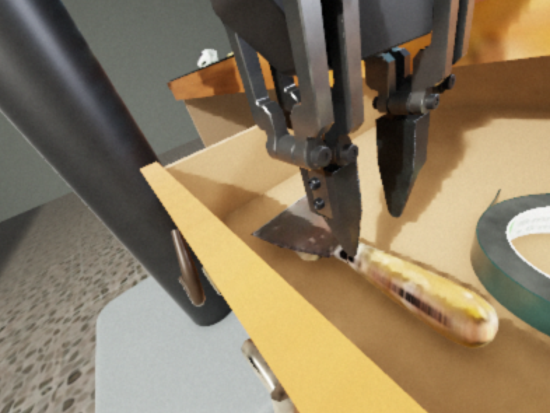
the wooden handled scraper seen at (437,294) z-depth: 112 mm
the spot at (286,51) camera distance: 68 mm
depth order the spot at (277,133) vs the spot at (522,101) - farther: the spot at (522,101)
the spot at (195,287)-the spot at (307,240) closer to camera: the spot at (195,287)
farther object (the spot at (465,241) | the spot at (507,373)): the spot at (465,241)
